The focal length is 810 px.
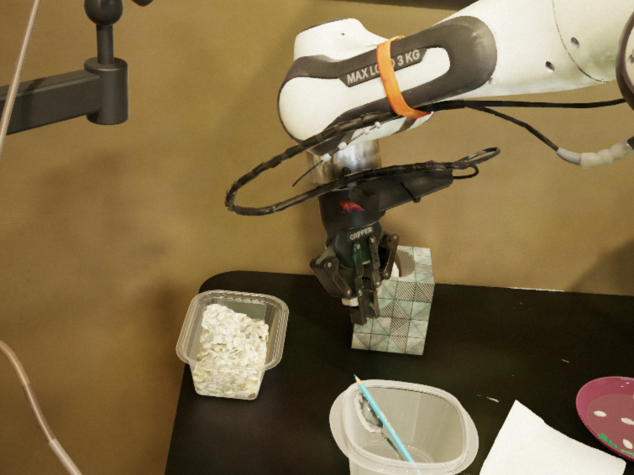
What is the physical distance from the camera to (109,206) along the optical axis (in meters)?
1.369

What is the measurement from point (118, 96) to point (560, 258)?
1.028 meters

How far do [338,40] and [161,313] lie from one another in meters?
0.755

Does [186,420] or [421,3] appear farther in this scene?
[421,3]

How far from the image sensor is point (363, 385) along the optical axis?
40.47 inches

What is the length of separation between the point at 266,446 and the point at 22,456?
804 millimetres

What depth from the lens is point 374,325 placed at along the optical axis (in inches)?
48.54

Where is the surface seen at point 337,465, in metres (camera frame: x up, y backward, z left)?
(-0.290, -1.033, -0.026)

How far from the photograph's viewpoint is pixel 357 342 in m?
1.249

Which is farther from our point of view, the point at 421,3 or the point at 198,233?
the point at 198,233

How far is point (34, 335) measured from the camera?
1493 millimetres

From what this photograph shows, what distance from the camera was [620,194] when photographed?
1.380 m

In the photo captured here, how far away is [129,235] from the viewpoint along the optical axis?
139.7cm

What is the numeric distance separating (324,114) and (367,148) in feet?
0.513

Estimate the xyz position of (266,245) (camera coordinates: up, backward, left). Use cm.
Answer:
(-1.4, -141.3, 8.8)

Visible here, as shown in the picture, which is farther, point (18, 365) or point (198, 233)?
point (198, 233)

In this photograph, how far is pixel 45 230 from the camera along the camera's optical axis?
1389mm
